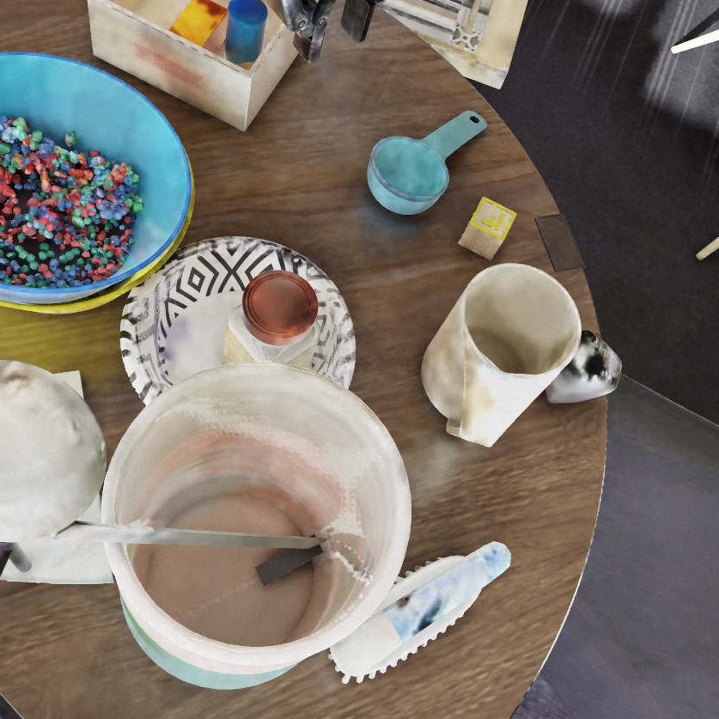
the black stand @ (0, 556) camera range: 432 mm
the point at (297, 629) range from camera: 527 mm
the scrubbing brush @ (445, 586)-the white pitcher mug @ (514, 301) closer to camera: The scrubbing brush
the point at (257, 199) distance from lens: 652 mm
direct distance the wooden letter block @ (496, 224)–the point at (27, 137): 331 mm
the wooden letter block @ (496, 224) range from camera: 648 mm
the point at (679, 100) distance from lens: 2224 mm
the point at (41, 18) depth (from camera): 679 mm
